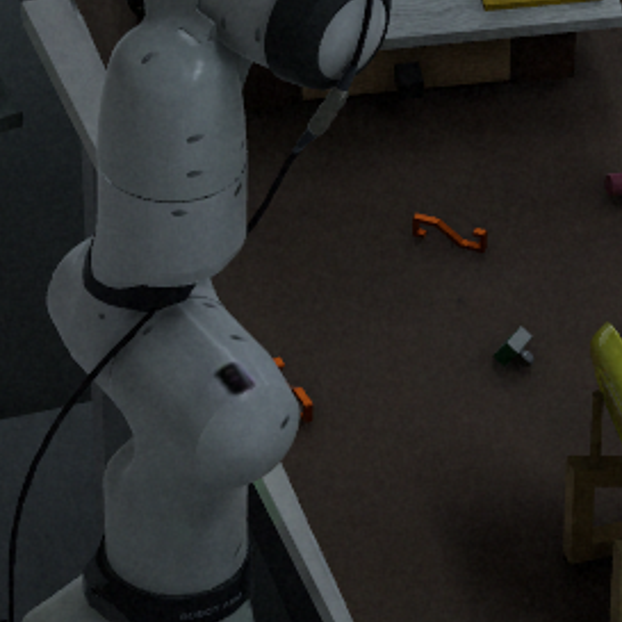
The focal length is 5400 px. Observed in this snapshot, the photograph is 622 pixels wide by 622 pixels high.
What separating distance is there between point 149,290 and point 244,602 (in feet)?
1.026

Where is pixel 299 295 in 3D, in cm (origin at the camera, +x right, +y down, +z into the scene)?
(-1.0, -1.3, 450.6)

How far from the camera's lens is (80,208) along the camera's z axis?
5.775 meters

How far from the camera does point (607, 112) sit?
469.1cm

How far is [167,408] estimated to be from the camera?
13.116 ft

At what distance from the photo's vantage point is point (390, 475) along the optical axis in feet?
14.225

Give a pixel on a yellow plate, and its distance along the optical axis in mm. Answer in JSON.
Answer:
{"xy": [618, 381], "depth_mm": 4060}

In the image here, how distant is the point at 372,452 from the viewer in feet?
14.294

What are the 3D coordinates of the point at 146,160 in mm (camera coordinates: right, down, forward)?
(-118, -108, 3895)

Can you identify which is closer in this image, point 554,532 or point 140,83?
point 140,83

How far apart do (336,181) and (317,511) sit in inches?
16.43

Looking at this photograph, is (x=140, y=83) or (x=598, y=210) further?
(x=598, y=210)

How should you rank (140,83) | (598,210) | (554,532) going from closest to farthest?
(140,83), (554,532), (598,210)

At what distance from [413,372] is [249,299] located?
0.539 ft

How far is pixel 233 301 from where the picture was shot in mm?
4500

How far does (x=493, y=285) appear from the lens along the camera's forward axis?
4.514 meters

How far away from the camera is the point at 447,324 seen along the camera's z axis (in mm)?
4477

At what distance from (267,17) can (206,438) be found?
0.332 meters
